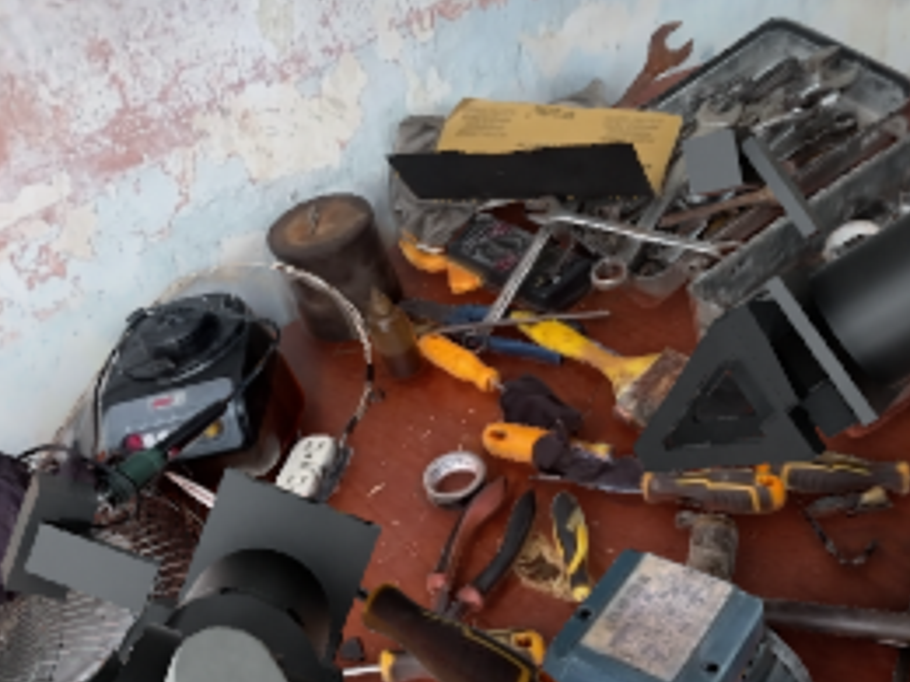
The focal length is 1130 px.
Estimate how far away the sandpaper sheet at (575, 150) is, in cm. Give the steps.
True size ~ 21.0 cm
Opposite edges: (423, 150), (672, 150)
Apparent size = 672 - 423 = 249 px
Depth = focal length * true size / apparent size = 1130 * 21.0 / 249 = 95.3 cm
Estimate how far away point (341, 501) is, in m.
0.85
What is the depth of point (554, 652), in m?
0.53
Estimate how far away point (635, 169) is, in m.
0.89
